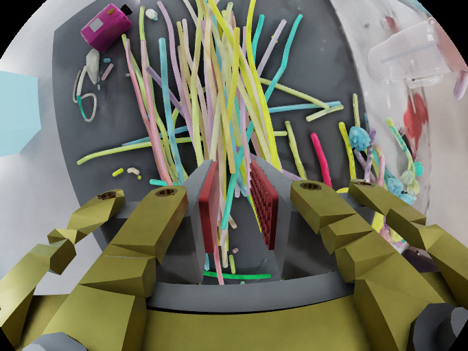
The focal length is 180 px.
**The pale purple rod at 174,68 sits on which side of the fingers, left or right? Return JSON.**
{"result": "left"}

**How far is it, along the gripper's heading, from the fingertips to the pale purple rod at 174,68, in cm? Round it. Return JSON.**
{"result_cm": 12}

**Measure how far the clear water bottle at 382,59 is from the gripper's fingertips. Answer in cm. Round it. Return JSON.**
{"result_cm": 28}

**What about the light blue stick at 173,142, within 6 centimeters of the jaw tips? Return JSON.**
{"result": false}

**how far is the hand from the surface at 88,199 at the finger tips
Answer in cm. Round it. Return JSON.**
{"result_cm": 26}

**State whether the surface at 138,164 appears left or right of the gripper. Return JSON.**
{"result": "left"}

